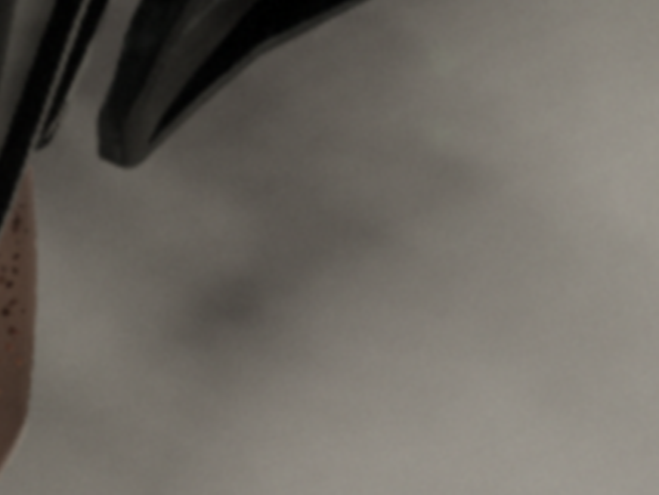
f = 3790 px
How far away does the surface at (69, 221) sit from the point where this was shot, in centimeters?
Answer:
50.1
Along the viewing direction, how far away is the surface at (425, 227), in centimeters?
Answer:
50.9
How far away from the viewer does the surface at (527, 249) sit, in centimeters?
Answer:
50.7
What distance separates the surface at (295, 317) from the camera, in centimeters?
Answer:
49.1
